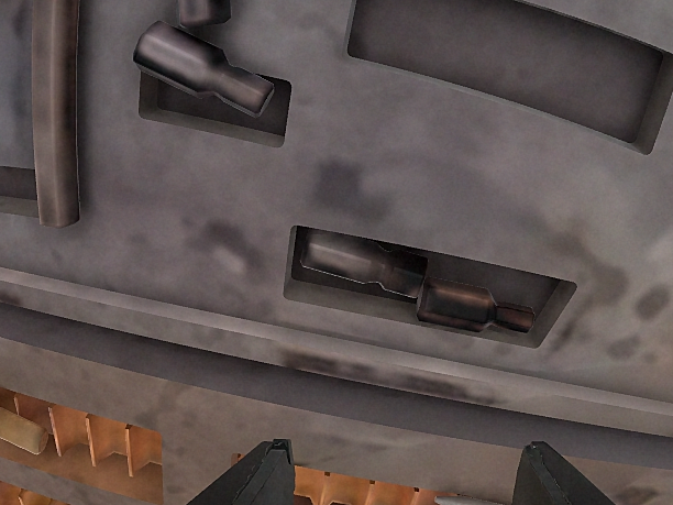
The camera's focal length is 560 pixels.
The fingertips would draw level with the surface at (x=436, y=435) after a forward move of 33 mm.
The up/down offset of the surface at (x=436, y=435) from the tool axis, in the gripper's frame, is 21 mm down.
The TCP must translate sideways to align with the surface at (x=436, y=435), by 7 mm right.
